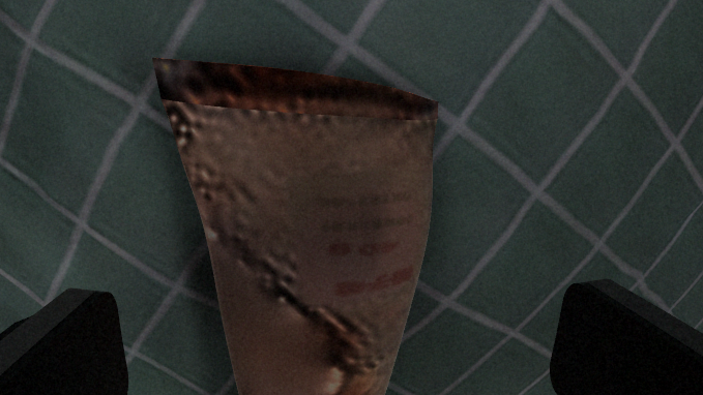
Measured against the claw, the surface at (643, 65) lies right.
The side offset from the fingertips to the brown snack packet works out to 0.9 centimetres to the left.
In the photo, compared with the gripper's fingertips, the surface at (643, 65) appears higher.
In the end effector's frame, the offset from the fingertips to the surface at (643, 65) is 10.4 centimetres to the right, 5.6 centimetres up and 5.1 centimetres forward.
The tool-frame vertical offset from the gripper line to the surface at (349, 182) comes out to 2.2 centimetres up.
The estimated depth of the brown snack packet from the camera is 11.0 centimetres.
